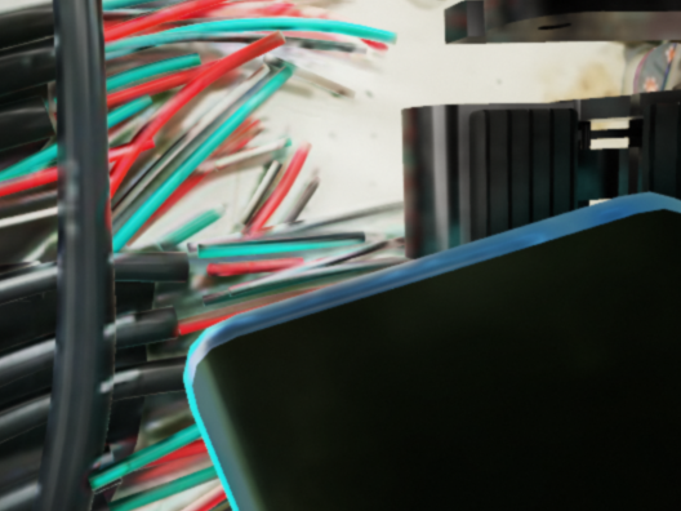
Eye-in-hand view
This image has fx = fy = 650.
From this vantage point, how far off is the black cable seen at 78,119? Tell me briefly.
Roughly 109 millimetres.
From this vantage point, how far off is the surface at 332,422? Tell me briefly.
Roughly 91 millimetres.
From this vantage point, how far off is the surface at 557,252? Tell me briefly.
Roughly 87 millimetres.
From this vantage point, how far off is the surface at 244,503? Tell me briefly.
Roughly 93 millimetres.
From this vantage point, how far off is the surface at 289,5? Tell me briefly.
Roughly 139 millimetres.
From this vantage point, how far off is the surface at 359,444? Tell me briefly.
Roughly 92 millimetres.
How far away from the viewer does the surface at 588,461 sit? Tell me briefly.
Looks like 97 millimetres.
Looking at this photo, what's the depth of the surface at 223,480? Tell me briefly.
Roughly 92 millimetres.
